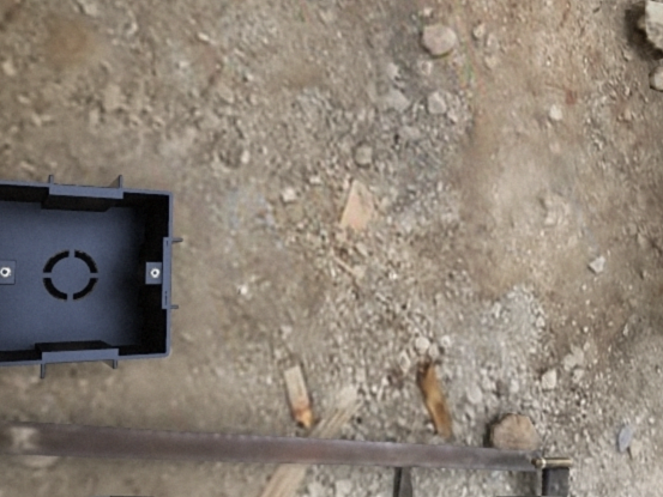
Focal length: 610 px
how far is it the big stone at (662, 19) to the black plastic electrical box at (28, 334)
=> 43.5 centimetres
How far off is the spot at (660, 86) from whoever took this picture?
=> 43.8 centimetres
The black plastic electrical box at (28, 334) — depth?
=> 24.9 centimetres
